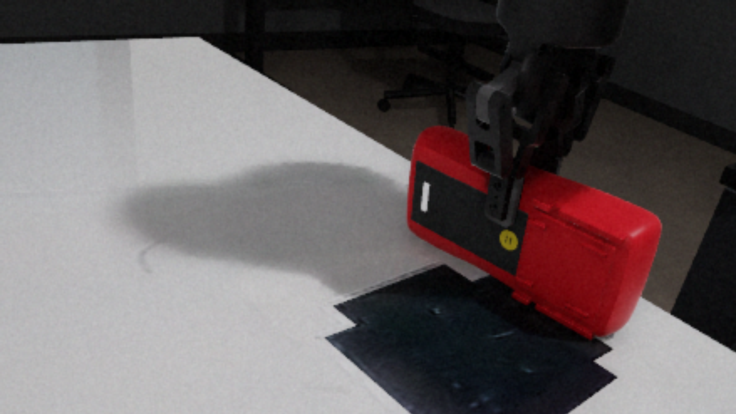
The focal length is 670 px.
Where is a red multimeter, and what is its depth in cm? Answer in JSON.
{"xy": [597, 270], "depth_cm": 42.1}
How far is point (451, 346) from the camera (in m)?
0.419
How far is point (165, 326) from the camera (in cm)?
39.1
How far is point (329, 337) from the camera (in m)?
0.406
